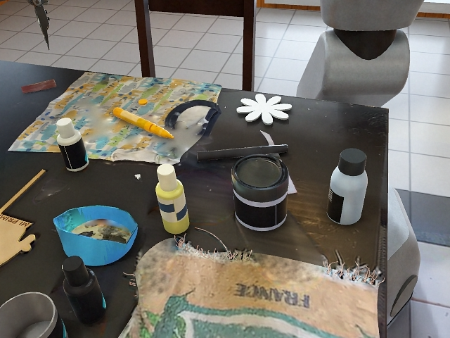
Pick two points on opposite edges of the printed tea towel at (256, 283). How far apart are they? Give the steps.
Real size ≈ 28.3 cm
Edges: (136, 283), (379, 283)
Size in the image = 379 - 136 = 243 px
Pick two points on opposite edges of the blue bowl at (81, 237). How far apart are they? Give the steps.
Real size ≈ 9.3 cm
Edges: (61, 240), (137, 229)
Size in the image = √((137 - 61)² + (240 - 229)²) = 77 px
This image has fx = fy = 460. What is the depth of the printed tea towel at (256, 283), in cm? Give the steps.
Distance from the camera = focal length × real size / size in the image = 460 × 28.3 / 243 = 53.6 cm
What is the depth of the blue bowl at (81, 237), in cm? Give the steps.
Distance from the camera = focal length × real size / size in the image = 460 × 9.3 / 77 = 55.6 cm
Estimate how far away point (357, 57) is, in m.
0.902
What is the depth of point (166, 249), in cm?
57.8
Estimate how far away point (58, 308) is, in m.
0.519
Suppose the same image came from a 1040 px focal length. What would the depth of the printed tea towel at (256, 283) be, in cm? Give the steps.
Distance from the camera = focal length × real size / size in the image = 1040 × 28.3 / 243 = 121.1 cm
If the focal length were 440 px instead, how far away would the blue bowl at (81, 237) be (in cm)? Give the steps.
Distance from the camera = focal length × real size / size in the image = 440 × 9.3 / 77 = 53.1 cm
